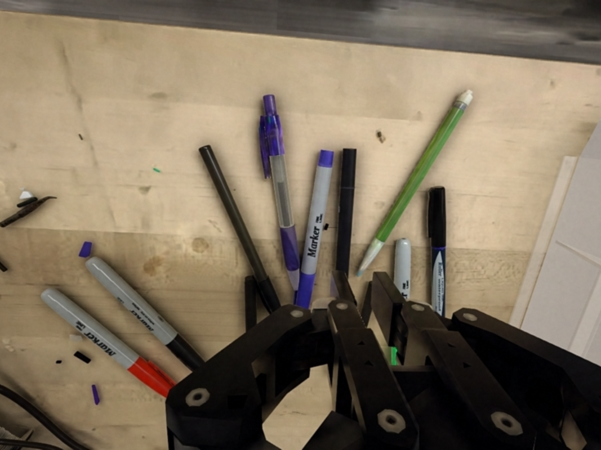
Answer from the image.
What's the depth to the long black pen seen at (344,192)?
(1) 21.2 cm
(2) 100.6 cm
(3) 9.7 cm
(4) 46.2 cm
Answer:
(1) 21.2 cm
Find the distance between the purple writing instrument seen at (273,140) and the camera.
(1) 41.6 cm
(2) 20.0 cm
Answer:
(2) 20.0 cm
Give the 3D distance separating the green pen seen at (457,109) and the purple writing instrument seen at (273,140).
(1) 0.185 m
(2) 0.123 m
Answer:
(2) 0.123 m
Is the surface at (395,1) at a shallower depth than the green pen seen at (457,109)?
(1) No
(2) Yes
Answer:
(1) No
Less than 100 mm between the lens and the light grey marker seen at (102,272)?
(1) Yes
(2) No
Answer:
(2) No
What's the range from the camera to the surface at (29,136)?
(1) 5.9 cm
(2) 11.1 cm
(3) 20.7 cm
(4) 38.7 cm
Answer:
(3) 20.7 cm
